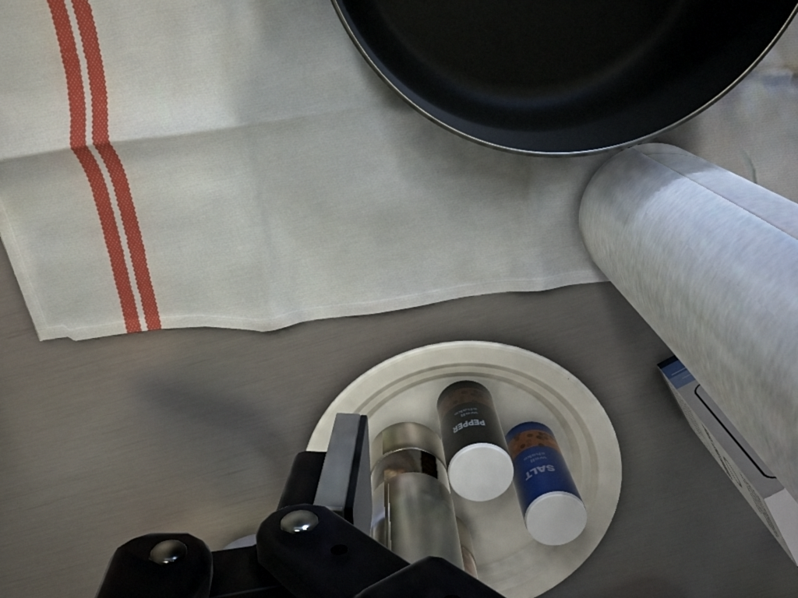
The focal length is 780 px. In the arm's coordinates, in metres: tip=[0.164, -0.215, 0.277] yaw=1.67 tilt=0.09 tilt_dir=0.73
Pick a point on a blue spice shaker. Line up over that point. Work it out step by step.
Blue spice shaker: at (557, 498)
Where the gripper would land: (440, 149)
Offset right in the image ≈ 0.068 m
Offset up in the image ≈ -0.195 m
Image right, in the arm's axes = (cos(yaw), sin(yaw)) = (cos(1.67), sin(1.67)) = (-0.099, 0.995)
Image up, in the arm's axes = (-sin(yaw), cos(yaw)) = (-0.995, -0.099)
Move = offset right · image right + offset up · image up = 0.068 · (-0.099, 0.995) + (-0.195) · (-0.995, -0.099) = (0.187, 0.087) m
New position = tip + move = (0.164, -0.215) + (0.187, 0.087) = (0.351, -0.128) m
Length of the move = √(0.187² + 0.087²) = 0.206 m
Lined up already (within 0.02 m)? 0.206 ≥ 0.02, so no
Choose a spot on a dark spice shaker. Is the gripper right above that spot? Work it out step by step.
Dark spice shaker: at (472, 411)
Where the gripper would land: (440, 149)
Offset right in the image ≈ 0.020 m
Offset up in the image ≈ -0.159 m
Image right, in the arm's axes = (cos(yaw), sin(yaw)) = (cos(1.67), sin(1.67)) = (-0.099, 0.995)
Image up, in the arm's axes = (-sin(yaw), cos(yaw)) = (-0.995, -0.099)
Move = offset right · image right + offset up · image up = 0.020 · (-0.099, 0.995) + (-0.159) · (-0.995, -0.099) = (0.156, 0.036) m
New position = tip + move = (0.164, -0.215) + (0.156, 0.036) = (0.320, -0.179) m
Length of the move = √(0.156² + 0.036²) = 0.160 m
Lined up (within 0.02 m)? 0.160 ≥ 0.02, so no
